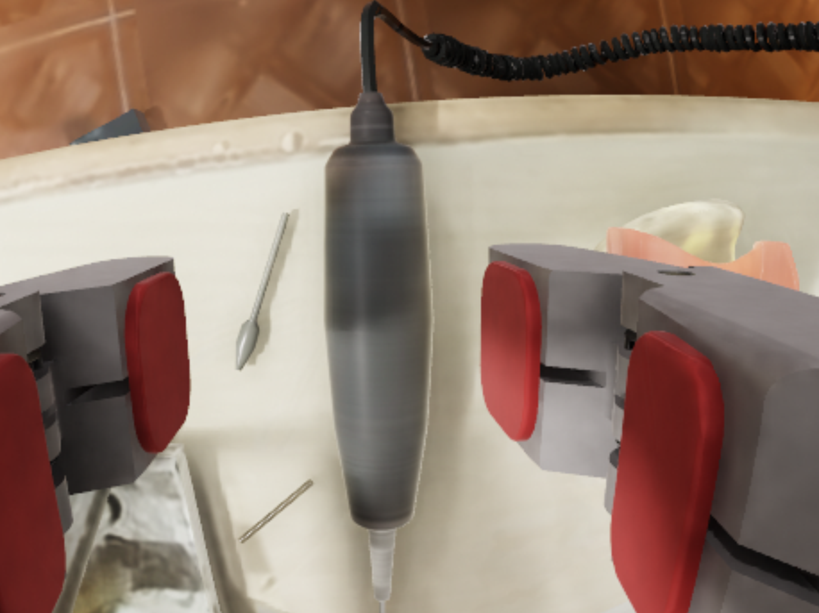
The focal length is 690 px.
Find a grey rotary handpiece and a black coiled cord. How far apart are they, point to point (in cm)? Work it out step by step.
Grey rotary handpiece: pixel (387, 199), depth ≈ 17.1 cm
Black coiled cord: pixel (810, 33), depth ≈ 21.8 cm
Difference across the image ≈ 21.4 cm
Depth difference = 21.8 − 17.1 = 4.7 cm
Distance = √(difference across the image² + depth difference²) = √(21.4² + 4.7²) = 21.9 cm
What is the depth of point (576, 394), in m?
0.107
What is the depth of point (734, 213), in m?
0.168
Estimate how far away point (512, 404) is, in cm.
11.9
